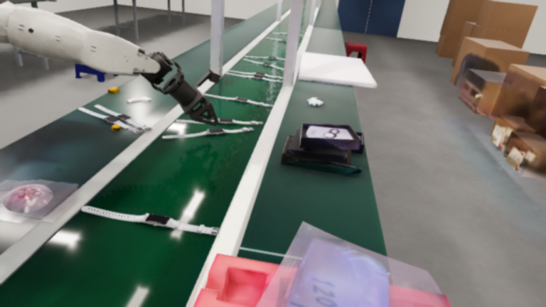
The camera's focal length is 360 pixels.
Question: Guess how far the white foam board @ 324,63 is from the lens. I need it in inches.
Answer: 77.1

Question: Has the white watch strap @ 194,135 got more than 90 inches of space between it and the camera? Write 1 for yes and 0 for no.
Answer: 0

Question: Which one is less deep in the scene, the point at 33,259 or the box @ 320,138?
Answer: point at 33,259

